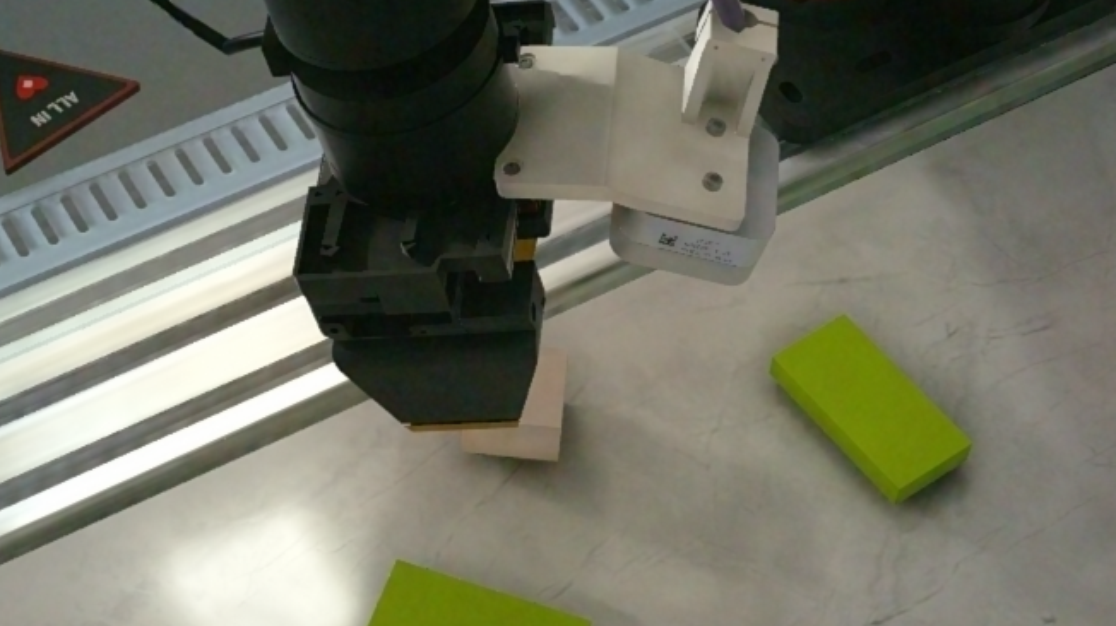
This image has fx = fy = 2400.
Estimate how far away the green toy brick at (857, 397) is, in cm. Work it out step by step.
True size ~ 6.5 cm
Edge pixels: (799, 339), (937, 477)
Apparent size = sqrt((937 - 799)**2 + (477 - 339)**2) = 195 px
Distance = focal length * true size / apparent size = 2400 * 6.5 / 195 = 80.0 cm
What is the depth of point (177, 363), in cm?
80.6
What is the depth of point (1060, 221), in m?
0.851
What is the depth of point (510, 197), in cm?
66.0
